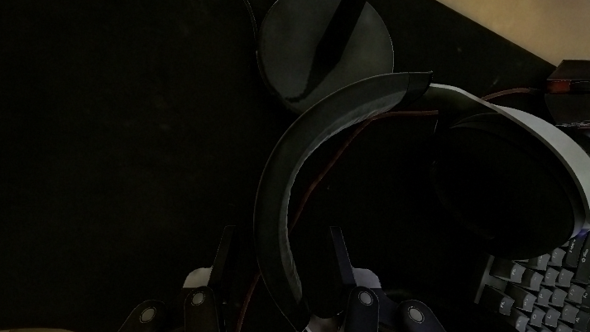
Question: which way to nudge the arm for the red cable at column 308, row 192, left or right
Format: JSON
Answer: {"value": "right"}

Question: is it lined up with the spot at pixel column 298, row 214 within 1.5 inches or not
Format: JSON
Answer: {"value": true}

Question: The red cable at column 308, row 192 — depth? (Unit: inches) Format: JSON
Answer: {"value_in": 7.0}

